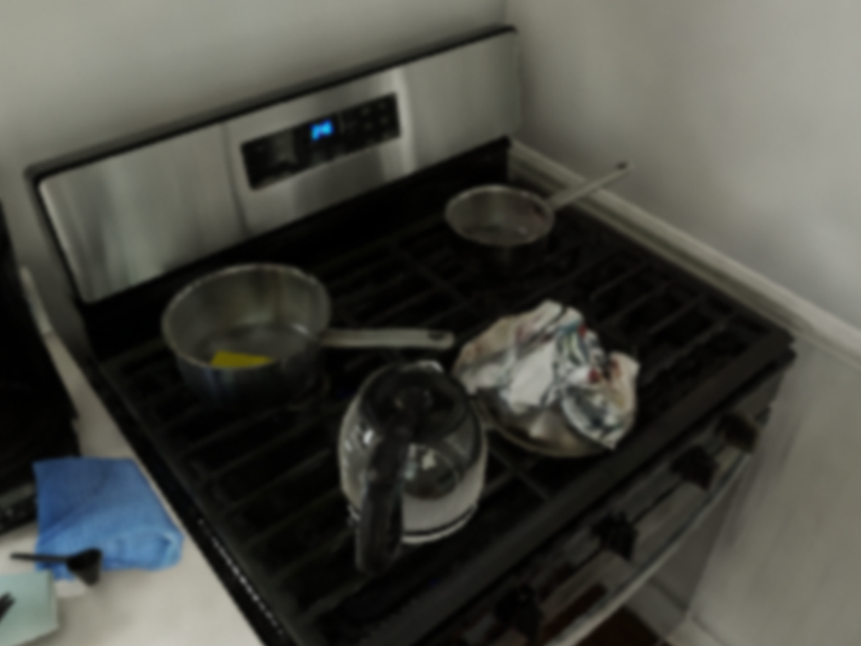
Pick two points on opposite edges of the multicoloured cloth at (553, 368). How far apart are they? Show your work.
Physical size ≈ 19.8 cm
Opposite edges: (483, 333), (632, 408)
Apparent size = √((632 − 483)² + (408 − 333)²) = 167 px
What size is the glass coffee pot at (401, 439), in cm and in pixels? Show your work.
Physical size ≈ 17.8 cm
Opposite edges: (396, 364), (428, 540)
Apparent size = √((428 − 396)² + (540 − 364)²) = 179 px
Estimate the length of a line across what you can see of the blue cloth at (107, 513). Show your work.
Physical size ≈ 13.4 cm
Opposite edges: (39, 513), (168, 513)
Apparent size = 168 − 39 = 129 px
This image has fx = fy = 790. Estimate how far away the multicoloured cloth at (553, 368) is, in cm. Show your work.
Distance from the camera = focal length × physical size ÷ apparent size = 790 × 19.8 ÷ 167 = 93.7 cm
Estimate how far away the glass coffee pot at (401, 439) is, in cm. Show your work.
Distance from the camera = focal length × physical size ÷ apparent size = 790 × 17.8 ÷ 179 = 78.6 cm
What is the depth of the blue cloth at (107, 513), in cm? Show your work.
Distance from the camera = focal length × physical size ÷ apparent size = 790 × 13.4 ÷ 129 = 82.1 cm
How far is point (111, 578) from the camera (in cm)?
81.2
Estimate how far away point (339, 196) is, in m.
1.146
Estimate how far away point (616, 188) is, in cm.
134.4
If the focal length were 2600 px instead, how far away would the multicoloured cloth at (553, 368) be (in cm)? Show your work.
Distance from the camera = focal length × physical size ÷ apparent size = 2600 × 19.8 ÷ 167 = 308.3 cm
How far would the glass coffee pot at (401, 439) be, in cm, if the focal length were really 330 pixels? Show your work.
Distance from the camera = focal length × physical size ÷ apparent size = 330 × 17.8 ÷ 179 = 32.8 cm
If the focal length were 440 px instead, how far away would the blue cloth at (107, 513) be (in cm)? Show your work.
Distance from the camera = focal length × physical size ÷ apparent size = 440 × 13.4 ÷ 129 = 45.7 cm
